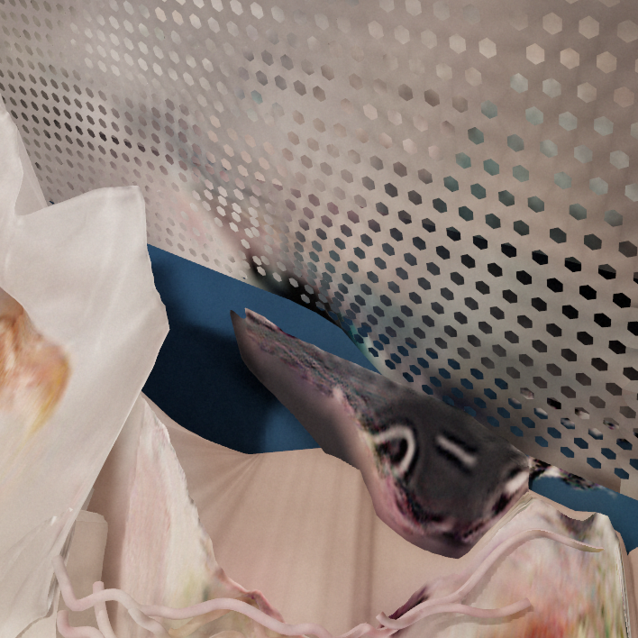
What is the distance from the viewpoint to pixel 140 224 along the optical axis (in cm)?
33.6

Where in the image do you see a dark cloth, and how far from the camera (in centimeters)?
[428,498], 32.3 centimeters

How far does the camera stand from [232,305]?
0.457 m

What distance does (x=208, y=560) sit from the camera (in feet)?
0.824

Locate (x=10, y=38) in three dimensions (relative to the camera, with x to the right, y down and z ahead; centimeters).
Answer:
(-17.4, -15.8, 46.2)

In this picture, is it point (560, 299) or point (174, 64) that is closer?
point (560, 299)

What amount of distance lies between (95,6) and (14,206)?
116mm

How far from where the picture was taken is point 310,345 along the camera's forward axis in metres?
0.368

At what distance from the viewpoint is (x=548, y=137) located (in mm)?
252

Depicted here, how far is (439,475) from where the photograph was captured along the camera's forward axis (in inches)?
12.97

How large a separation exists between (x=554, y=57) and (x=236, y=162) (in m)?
0.173

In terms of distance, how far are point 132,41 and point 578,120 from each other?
0.224 m

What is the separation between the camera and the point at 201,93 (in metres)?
0.362

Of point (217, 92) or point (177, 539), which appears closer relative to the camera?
point (177, 539)

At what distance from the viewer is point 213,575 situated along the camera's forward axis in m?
0.247

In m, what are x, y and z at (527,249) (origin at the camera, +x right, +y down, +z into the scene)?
(0.070, -0.024, 0.275)

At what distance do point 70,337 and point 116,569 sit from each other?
0.105 meters

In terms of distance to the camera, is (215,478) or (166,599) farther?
(215,478)
